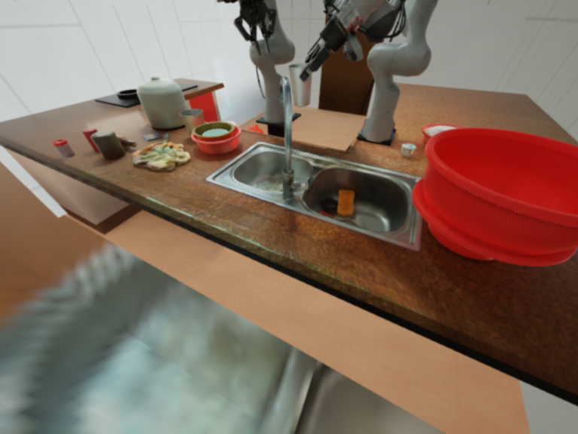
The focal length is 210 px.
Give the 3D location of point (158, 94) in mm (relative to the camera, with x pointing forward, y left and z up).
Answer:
(1111, 682, 640)

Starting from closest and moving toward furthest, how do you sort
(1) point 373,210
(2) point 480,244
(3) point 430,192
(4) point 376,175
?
1. (2) point 480,244
2. (3) point 430,192
3. (4) point 376,175
4. (1) point 373,210

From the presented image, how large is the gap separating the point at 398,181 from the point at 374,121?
0.366 metres

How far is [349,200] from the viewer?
98.1cm

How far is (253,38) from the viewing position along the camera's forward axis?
26.21 inches

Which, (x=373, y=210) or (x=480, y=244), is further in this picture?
(x=373, y=210)

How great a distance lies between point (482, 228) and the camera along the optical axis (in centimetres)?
44.2

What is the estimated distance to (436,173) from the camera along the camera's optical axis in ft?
1.619

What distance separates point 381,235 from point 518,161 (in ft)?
1.387

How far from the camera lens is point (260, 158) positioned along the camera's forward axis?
3.559ft

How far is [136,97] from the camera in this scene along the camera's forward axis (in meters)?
1.680

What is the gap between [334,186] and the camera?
1.023 meters

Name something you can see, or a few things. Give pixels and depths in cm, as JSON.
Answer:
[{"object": "red tub", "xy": [434, 223], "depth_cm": 52.4}, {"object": "steel tumbler", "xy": [304, 99], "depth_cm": 73.9}, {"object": "large domed container", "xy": [154, 98], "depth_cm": 111.7}, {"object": "cloth towel", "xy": [163, 160], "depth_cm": 92.0}, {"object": "red colander", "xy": [501, 175], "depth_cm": 63.0}, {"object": "basin", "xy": [203, 127], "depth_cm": 106.7}]

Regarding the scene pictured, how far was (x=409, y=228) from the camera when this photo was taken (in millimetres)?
674

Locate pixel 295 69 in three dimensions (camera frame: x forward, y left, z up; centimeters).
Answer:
(67.7, -2.1, 46.9)

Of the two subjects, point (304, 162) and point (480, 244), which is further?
point (304, 162)

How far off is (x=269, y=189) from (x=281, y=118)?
522mm

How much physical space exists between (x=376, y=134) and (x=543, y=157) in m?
0.610
